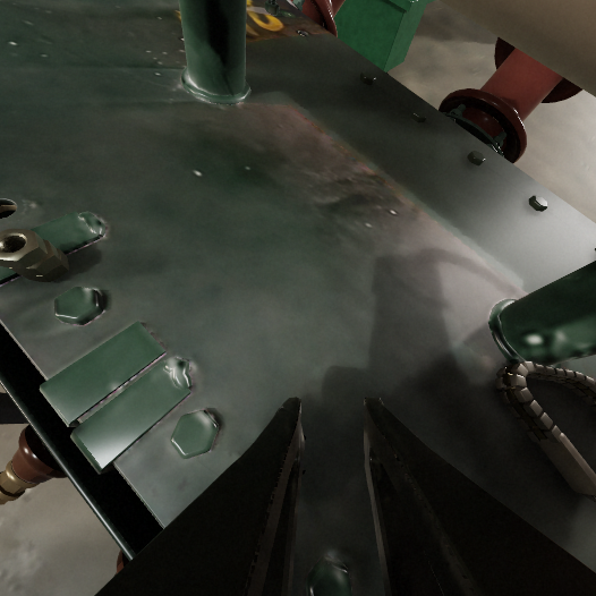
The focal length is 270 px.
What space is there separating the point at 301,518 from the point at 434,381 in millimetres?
92

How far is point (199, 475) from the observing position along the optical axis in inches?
4.41

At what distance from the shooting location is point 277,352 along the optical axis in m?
0.14

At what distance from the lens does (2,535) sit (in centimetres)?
71.2

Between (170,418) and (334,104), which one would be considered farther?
(334,104)

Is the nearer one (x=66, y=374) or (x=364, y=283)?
(x=66, y=374)

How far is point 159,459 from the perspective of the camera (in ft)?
0.37

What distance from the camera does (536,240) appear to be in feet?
0.71

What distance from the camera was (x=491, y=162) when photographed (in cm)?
25.9

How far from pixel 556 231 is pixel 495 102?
0.603 feet

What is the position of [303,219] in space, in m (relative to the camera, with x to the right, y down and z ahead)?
(0.005, -0.054, 0.178)

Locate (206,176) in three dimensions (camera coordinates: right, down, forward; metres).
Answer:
(-0.058, -0.082, 0.178)

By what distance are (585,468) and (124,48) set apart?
1.355 feet

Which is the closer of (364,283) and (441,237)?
(364,283)

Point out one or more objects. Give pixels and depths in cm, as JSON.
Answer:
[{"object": "metal hex nut", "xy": [5, 240], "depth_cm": 11.8}]

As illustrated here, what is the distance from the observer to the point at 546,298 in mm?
139

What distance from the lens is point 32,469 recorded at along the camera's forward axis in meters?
0.21

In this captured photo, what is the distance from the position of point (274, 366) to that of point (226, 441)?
36 millimetres
